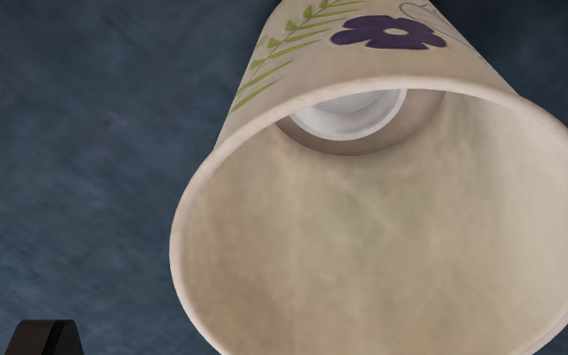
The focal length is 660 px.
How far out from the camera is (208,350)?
25.1cm

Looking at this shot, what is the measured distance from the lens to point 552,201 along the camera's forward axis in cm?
12.6

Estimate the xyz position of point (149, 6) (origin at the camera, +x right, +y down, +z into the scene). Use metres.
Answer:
(-0.036, -0.045, 0.175)

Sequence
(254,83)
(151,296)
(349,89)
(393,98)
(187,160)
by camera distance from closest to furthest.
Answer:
(349,89) < (254,83) < (393,98) < (187,160) < (151,296)

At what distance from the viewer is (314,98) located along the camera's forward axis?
0.315 ft

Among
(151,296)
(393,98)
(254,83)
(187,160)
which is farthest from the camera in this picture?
(151,296)

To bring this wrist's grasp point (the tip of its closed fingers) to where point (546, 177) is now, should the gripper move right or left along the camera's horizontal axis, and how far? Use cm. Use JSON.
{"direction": "right", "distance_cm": 3.9}

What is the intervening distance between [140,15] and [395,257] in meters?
0.092

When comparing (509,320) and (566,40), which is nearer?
(509,320)

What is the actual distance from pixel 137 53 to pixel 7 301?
0.370ft

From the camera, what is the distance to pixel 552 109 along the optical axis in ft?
0.626

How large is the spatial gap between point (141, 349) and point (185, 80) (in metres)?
0.115

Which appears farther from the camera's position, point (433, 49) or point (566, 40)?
point (566, 40)

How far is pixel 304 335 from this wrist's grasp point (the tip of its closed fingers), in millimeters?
37

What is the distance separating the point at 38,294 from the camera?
0.235 metres

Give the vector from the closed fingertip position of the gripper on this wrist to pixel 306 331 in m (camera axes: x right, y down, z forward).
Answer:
(-0.007, 0.009, 0.036)

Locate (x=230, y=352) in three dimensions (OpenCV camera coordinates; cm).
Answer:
(-1.0, 3.4, 12.8)

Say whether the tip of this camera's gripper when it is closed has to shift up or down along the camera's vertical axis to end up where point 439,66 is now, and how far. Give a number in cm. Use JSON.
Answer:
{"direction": "up", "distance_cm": 4.2}

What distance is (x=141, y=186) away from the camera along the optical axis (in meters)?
0.208

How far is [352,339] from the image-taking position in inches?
5.69

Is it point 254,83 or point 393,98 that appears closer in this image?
point 254,83

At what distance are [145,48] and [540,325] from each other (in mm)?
121

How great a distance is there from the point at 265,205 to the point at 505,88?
7.1 cm

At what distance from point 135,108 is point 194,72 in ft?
0.070

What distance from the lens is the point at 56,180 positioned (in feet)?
0.680

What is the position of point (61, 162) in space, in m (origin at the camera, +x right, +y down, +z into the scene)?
(-0.069, -0.005, 0.203)

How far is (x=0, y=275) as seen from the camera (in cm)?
23.0
